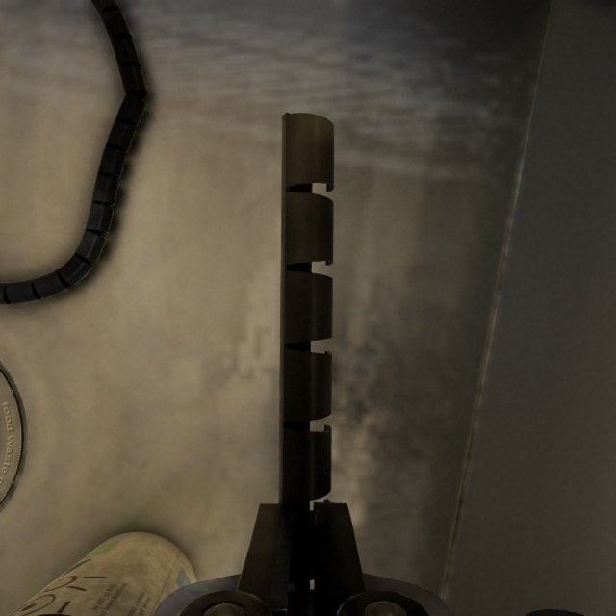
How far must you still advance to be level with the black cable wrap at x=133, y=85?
Estimated 13.5 cm.

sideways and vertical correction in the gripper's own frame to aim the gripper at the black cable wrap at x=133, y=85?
Move 8.3 cm left and 15.7 cm up.

